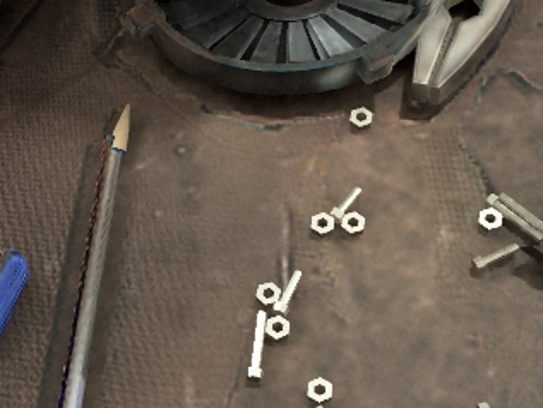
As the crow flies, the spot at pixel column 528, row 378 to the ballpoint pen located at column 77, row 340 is 0.136 m.
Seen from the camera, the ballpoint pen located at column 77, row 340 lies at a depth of 0.462 m.
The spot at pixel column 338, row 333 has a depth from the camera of 0.470 m.
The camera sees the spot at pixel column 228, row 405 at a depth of 0.458 m.
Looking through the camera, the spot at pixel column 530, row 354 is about 0.465 m away.
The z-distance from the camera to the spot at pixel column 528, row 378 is 0.461 m.
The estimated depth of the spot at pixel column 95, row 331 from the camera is 0.472 m.
